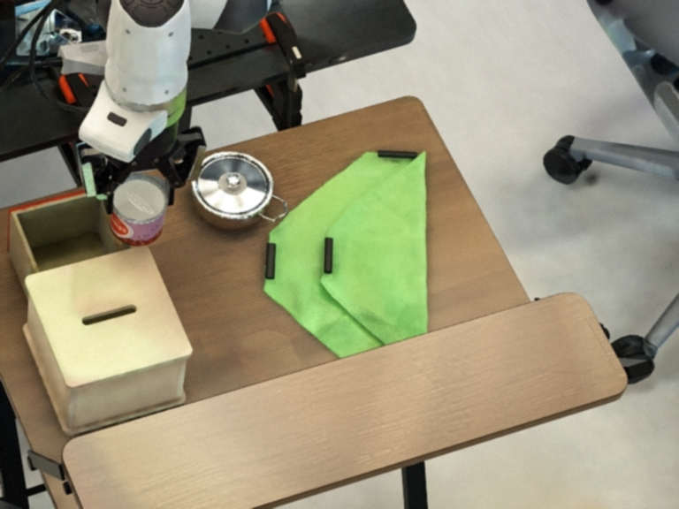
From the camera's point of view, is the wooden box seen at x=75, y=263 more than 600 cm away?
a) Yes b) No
b) No
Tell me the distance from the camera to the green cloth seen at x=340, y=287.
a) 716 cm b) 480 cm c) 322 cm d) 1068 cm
c) 322 cm
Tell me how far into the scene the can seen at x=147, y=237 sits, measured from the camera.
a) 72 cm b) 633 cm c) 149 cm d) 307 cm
d) 307 cm
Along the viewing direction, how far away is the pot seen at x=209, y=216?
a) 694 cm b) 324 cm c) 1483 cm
b) 324 cm
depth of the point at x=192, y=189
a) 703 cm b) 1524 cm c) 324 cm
c) 324 cm
